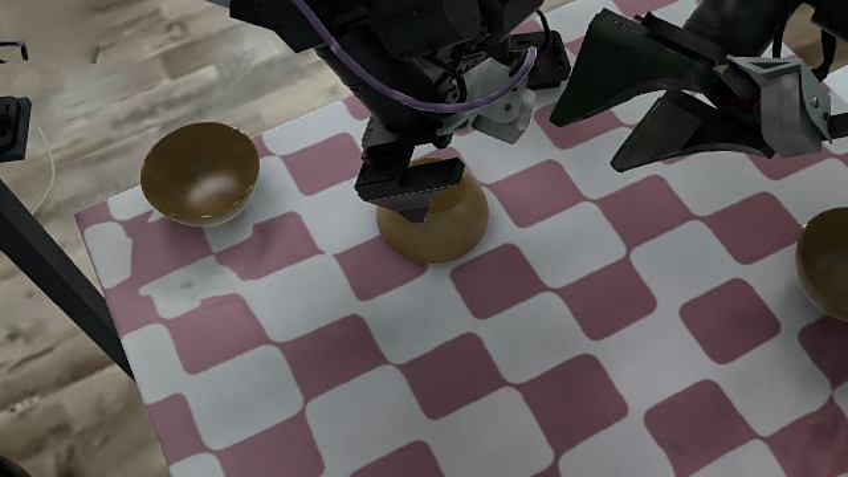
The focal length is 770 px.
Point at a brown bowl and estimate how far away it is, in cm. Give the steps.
Pixel: (191, 166)
Edges: (140, 174), (259, 174)
Apparent span = 259 - 140 = 119 px
Actual span ~ 12.1 cm
Depth = focal length * actual span / apparent span = 770 * 12.1 / 119 = 78.3 cm
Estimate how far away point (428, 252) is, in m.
0.76
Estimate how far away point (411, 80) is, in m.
0.62
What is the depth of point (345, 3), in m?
0.55
